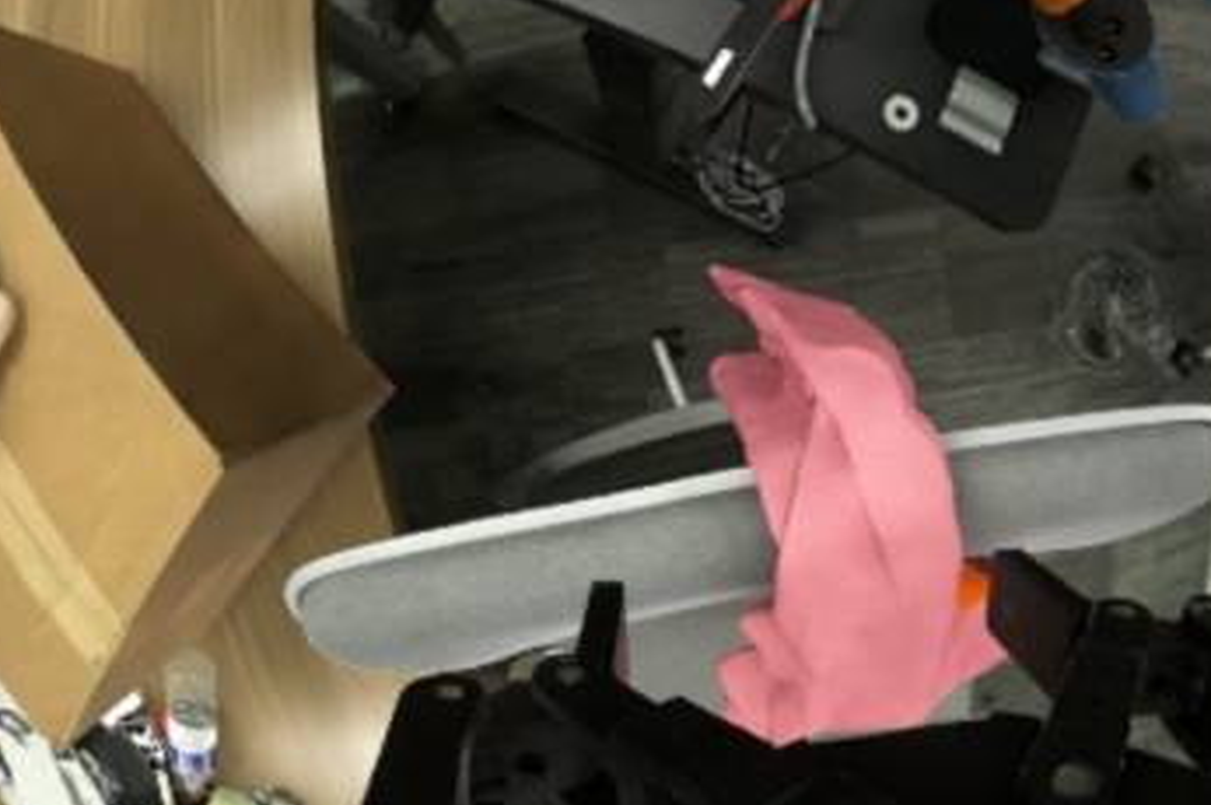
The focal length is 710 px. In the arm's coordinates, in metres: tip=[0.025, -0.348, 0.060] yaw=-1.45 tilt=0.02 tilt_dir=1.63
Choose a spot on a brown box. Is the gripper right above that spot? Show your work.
Brown box: at (96, 575)
Where the gripper would land: (771, 504)
Offset right in the picture ≈ -0.398 m
Offset up in the picture ≈ -0.071 m
Picture right, in the arm's axes = (cos(yaw), sin(yaw)) = (cos(-1.45), sin(-1.45)) = (0.121, -0.993)
Picture up, in the arm's axes = (-sin(yaw), cos(yaw)) = (0.993, 0.121)
Move = offset right * picture right + offset up * picture up = -0.398 * (0.121, -0.993) + (-0.071) * (0.993, 0.121) = (-0.119, 0.387) m
Goal = tip + move = (0.025, -0.348) + (-0.119, 0.387) = (-0.094, 0.039) m
Length of the move = sqrt((-0.119)^2 + 0.387^2) = 0.405 m
Lined up (within 0.02 m)? 0.405 >= 0.02, so no
